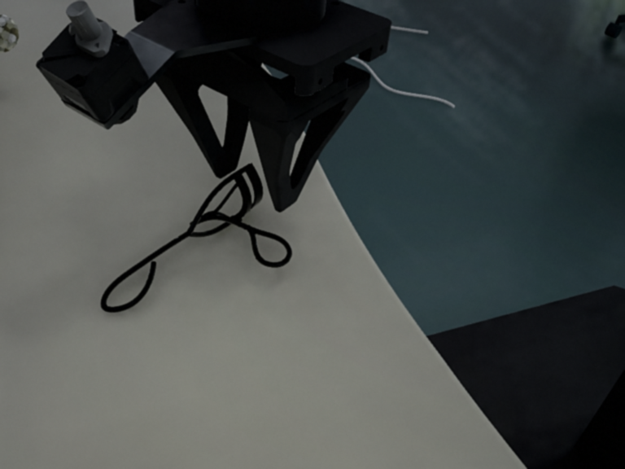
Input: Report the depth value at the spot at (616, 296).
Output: 43.3 inches.
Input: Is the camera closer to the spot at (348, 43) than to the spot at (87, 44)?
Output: Nope.
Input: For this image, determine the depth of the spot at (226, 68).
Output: 11.0 inches.
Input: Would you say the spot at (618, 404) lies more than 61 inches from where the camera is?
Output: Nope.
